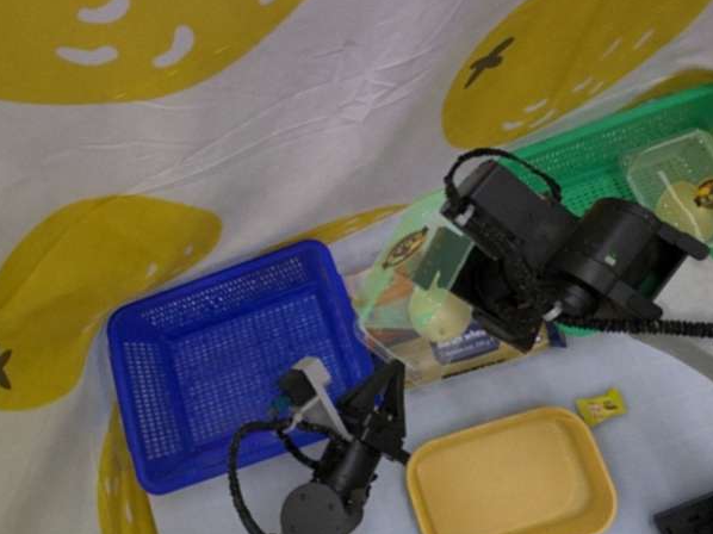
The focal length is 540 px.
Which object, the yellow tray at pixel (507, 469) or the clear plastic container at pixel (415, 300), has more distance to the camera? the yellow tray
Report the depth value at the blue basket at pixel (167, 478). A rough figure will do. 71 centimetres
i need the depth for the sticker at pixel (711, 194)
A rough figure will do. 77 centimetres
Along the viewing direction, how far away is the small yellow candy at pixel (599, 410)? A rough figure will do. 77 centimetres
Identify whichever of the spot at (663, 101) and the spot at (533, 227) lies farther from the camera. the spot at (663, 101)
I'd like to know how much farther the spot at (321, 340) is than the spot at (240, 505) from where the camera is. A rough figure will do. 39 centimetres
